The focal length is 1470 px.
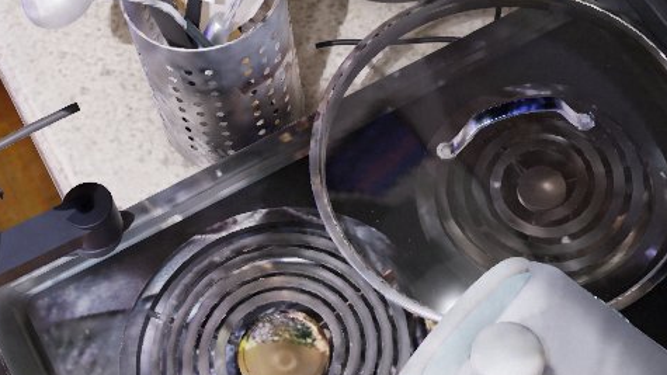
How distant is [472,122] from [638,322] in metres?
0.185

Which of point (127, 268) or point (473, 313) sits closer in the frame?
point (473, 313)

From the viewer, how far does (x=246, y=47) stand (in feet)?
3.417

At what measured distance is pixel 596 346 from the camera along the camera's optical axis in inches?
23.74

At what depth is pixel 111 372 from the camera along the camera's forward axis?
105.8 cm

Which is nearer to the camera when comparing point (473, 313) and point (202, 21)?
point (473, 313)

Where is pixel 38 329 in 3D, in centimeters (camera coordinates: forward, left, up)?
(107.9, 21.6, -10.4)

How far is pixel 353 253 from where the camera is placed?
1050 millimetres

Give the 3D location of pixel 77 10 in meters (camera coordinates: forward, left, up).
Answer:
(1.030, 0.179, 0.124)

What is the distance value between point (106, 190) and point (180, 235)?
0.376 meters

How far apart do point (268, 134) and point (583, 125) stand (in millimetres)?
249

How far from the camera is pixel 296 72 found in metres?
1.148

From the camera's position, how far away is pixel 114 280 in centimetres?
109.3

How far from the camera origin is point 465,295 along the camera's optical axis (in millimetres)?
619

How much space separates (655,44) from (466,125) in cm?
17.9

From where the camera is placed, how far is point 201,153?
116.2 cm
